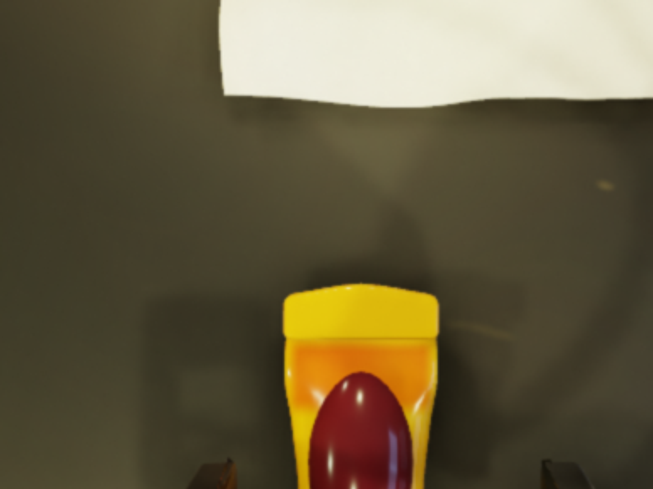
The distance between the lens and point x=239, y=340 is 17 centimeters.
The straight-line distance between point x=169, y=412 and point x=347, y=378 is 4 centimeters.
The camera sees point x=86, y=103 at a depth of 18 centimeters.
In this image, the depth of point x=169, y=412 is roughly 17 centimeters.
